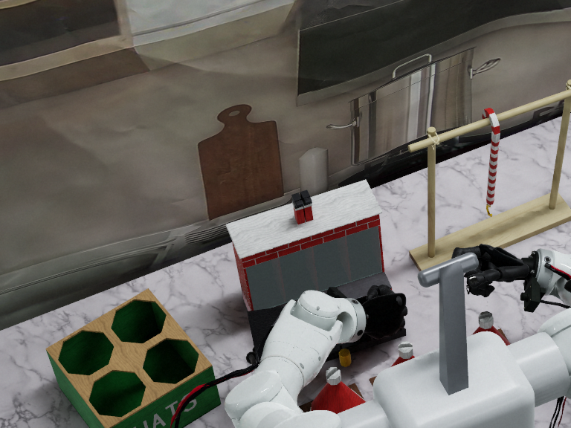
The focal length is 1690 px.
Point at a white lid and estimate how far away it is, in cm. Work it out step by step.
Position in the image: (335, 205)
Endpoints: (231, 238), (372, 192)
Span in pixels = sqrt((372 - 231)^2 + (238 - 192)^2) = 148 px
True span ≈ 27.7 cm
Depth = focal length * true span / span in pixels = 1690 * 27.7 / 148 = 316.3 cm
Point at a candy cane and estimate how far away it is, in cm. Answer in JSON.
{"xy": [494, 141], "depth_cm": 305.9}
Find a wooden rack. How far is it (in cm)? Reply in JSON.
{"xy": [501, 235], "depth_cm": 331.4}
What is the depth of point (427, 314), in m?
3.227
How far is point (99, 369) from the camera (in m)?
3.062
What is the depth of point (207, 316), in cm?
327.9
